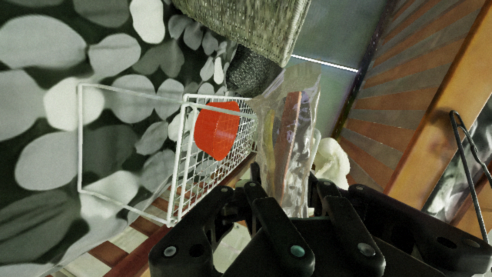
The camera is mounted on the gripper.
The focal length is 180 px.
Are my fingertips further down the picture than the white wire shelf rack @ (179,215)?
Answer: No
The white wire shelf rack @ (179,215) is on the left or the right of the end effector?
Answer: Left
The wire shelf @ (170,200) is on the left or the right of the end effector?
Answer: Left
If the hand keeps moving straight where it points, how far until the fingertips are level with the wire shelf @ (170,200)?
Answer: 0.128 m
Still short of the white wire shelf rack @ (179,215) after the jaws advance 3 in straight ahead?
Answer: Yes
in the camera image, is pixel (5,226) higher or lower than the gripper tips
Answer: Lower
